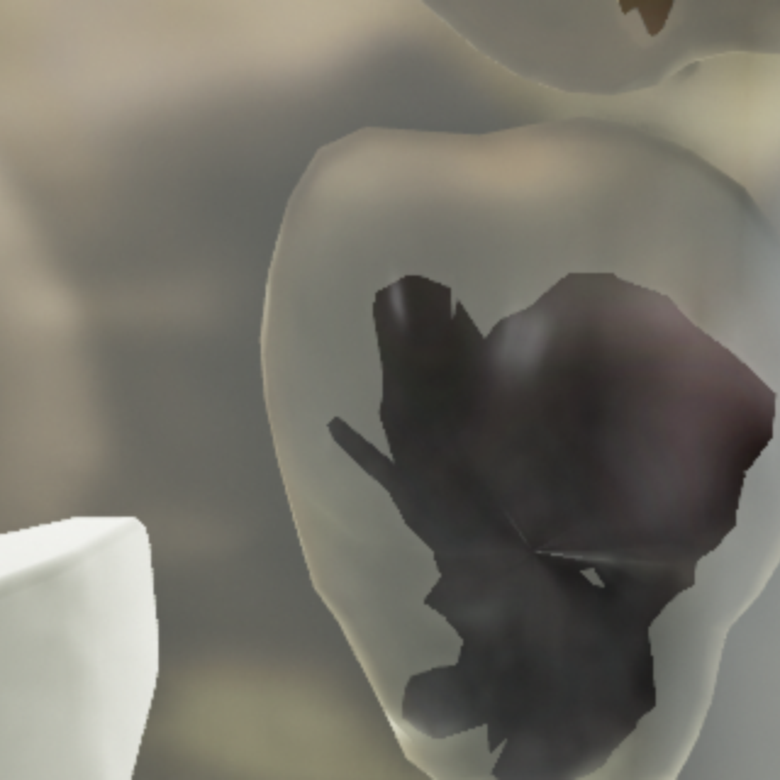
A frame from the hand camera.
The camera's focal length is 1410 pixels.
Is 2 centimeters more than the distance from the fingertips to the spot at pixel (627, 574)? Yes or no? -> yes
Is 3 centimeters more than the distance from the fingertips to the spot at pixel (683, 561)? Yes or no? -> yes
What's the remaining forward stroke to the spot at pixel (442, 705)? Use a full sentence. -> The gripper's remaining advance to be level with the spot at pixel (442, 705) is 0.007 meters.
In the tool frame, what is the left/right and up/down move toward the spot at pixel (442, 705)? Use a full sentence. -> The sideways and vertical offset from the gripper's axis to the spot at pixel (442, 705) is 0.006 meters left and 0.014 meters down.
